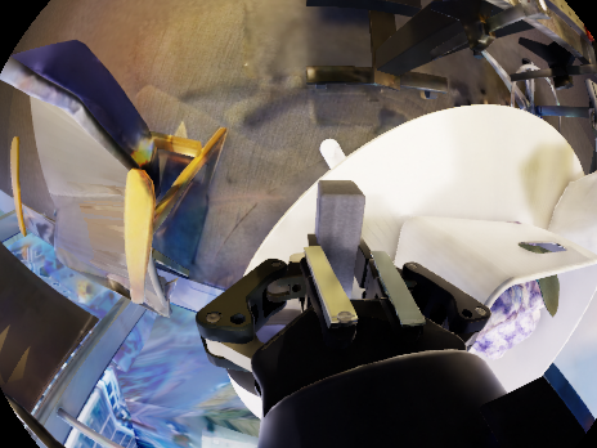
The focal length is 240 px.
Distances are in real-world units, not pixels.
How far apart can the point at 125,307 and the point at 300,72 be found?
1275mm

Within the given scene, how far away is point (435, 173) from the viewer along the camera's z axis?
0.248m

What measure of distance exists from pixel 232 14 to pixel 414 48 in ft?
2.628

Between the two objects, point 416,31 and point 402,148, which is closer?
point 402,148

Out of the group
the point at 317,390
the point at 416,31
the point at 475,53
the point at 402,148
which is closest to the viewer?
the point at 317,390

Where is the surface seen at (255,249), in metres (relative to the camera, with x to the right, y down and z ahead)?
(-0.203, 0.117, 1.100)

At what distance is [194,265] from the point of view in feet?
3.718

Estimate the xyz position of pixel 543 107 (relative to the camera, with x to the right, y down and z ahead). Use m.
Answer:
(1.133, -0.562, 0.580)

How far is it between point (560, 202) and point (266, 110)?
985 millimetres

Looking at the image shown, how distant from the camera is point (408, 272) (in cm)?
12.1

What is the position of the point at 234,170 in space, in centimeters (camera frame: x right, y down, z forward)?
(-27.3, -22.8, 97.5)

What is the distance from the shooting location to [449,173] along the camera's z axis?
0.812 feet

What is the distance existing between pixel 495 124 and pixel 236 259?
1.105 metres

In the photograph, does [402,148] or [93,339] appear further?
[93,339]

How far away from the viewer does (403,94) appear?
0.855 metres

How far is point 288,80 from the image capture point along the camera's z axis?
2.781ft

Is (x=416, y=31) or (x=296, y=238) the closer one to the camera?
(x=296, y=238)

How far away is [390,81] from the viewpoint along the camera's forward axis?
742mm

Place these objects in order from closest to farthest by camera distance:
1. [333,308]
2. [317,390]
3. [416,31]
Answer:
[317,390], [333,308], [416,31]

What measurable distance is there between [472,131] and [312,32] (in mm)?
887

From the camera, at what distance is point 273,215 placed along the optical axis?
1.044 m

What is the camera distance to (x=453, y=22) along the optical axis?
0.261 metres

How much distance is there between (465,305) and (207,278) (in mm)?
1230
